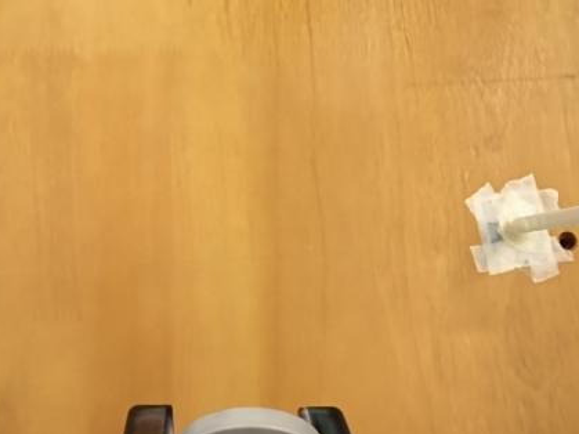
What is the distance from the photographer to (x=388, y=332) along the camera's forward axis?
33.5 cm

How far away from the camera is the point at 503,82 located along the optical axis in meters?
0.365

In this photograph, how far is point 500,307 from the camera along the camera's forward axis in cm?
34.3

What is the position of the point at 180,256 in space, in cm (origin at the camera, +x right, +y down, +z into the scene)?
(-5.1, 1.8, 33.0)

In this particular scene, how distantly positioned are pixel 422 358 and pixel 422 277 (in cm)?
3.7

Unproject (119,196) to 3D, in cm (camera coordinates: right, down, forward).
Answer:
(-8.0, -0.9, 33.2)

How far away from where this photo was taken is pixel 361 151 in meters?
0.350

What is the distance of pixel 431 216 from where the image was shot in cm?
34.8

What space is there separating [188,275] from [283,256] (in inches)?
1.77

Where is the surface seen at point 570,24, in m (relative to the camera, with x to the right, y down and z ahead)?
(0.138, -0.096, 0.375)

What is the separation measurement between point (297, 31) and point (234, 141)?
66mm

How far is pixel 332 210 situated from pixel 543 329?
0.108 m

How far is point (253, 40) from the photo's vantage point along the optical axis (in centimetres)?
35.5

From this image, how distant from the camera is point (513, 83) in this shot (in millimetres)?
365

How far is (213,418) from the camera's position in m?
0.085

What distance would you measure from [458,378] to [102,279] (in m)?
0.166

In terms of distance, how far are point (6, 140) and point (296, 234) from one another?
145 mm

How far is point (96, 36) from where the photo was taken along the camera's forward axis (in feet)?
1.136
